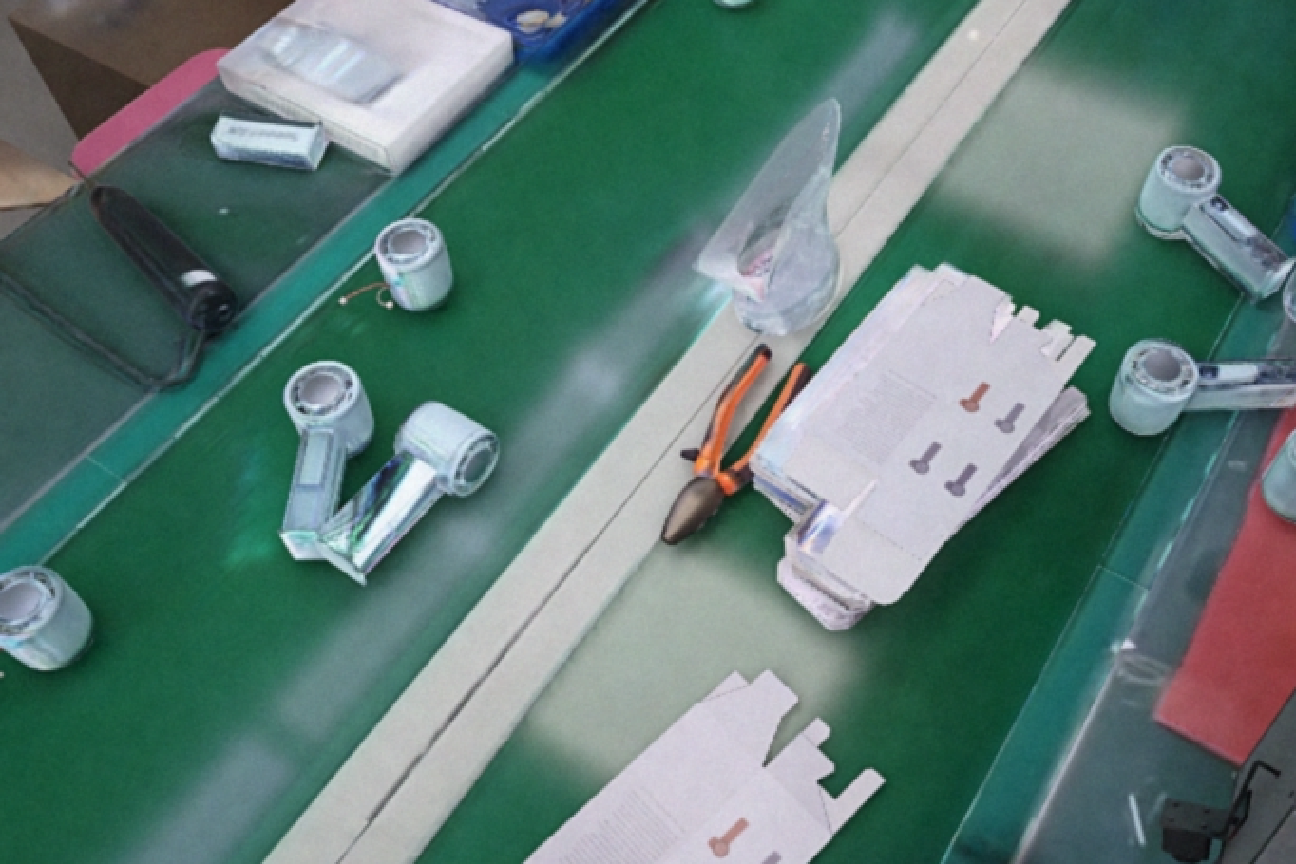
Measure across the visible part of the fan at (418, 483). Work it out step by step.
Actual size ~ 14.8 cm
Opposite edges: (347, 575), (469, 418)
Apparent size = sqrt((469 - 347)**2 + (575 - 418)**2) = 199 px
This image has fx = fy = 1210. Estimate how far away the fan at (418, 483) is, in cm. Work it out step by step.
Distance from the camera = focal length * actual size / apparent size = 1210 * 14.8 / 199 = 90.0 cm
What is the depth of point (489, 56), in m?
1.20
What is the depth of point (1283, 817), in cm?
55.9
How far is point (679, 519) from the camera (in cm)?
93.4
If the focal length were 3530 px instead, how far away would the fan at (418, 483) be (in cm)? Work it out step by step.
Distance from the camera = focal length * actual size / apparent size = 3530 * 14.8 / 199 = 262.5 cm
